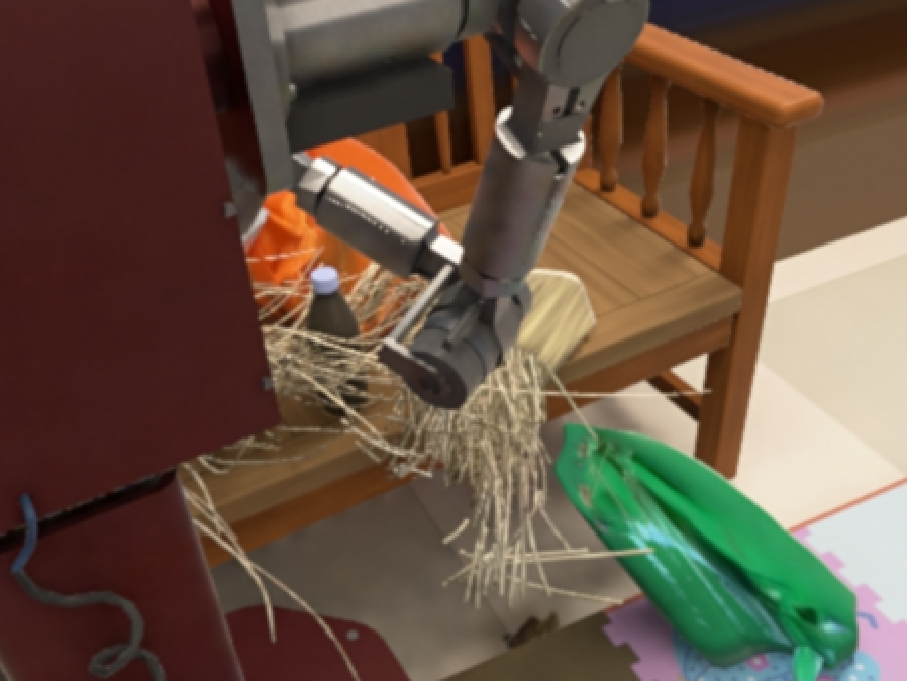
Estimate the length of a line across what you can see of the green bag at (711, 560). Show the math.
Real size ≈ 52.6 cm
Edge pixels: (567, 422), (825, 668)
Size in pixels = √((825 - 567)² + (668 - 422)²) = 356 px
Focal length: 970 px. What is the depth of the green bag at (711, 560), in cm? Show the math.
Depth = focal length × real size / size in pixels = 970 × 52.6 / 356 = 143.3 cm
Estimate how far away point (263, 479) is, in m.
1.222
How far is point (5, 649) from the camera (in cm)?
58.8
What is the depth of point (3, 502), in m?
0.508
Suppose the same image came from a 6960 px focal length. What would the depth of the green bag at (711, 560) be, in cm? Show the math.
Depth = focal length × real size / size in pixels = 6960 × 52.6 / 356 = 1028.4 cm
